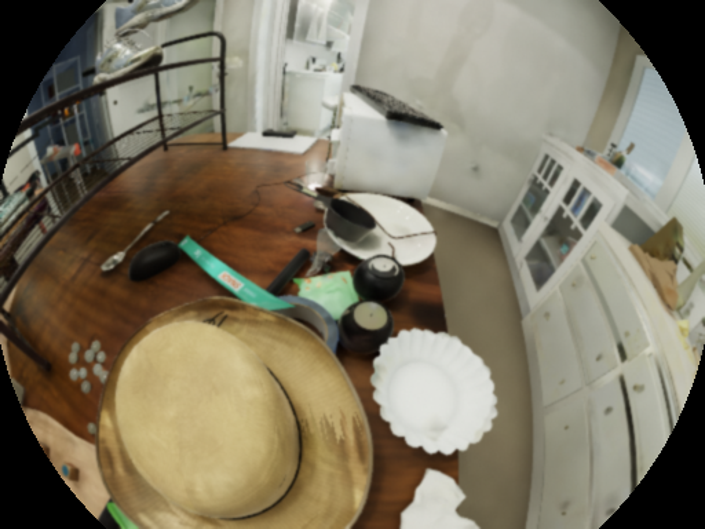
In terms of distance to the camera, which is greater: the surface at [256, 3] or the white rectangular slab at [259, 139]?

the surface at [256, 3]

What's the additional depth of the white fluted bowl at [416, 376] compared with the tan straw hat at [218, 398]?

about 16.3 centimeters

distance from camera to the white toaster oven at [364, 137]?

about 45.9 centimeters

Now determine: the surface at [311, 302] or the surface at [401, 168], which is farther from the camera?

the surface at [401, 168]

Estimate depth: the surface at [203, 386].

about 13.1 centimeters

